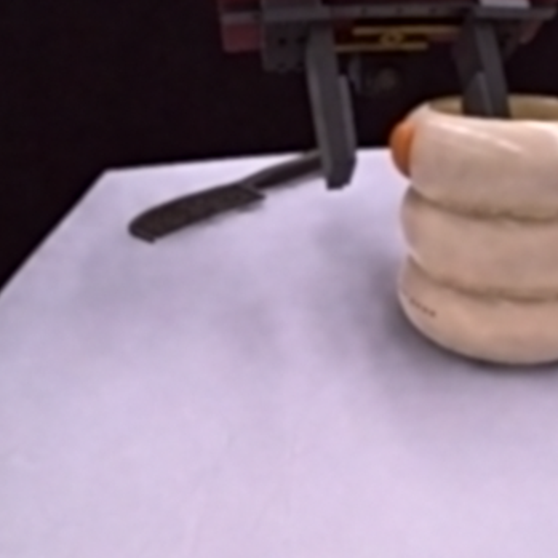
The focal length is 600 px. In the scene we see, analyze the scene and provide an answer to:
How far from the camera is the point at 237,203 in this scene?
449 mm

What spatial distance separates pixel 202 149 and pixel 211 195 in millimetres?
941

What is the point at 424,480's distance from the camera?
17.7 centimetres

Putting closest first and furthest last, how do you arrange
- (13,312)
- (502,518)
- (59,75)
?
(502,518), (13,312), (59,75)

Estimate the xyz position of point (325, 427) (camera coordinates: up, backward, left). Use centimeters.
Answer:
(-5.3, -20.9, -1.6)

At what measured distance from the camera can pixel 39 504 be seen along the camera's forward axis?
18.1 cm

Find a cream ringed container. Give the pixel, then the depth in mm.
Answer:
(507, 207), 201 mm

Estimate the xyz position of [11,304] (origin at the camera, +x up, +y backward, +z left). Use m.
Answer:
(-0.015, -0.326, 0.156)

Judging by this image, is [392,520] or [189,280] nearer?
[392,520]

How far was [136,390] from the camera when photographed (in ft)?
0.791

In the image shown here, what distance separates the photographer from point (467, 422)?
20.1 centimetres

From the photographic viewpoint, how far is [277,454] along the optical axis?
0.198m

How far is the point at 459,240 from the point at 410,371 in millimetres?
58

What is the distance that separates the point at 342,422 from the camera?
210 mm

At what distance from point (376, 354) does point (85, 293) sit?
177mm

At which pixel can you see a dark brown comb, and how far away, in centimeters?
(146,224), 42.7 centimeters

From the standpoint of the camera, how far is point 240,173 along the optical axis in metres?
0.560

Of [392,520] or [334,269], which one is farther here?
[334,269]

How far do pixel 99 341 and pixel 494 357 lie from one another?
7.16 inches
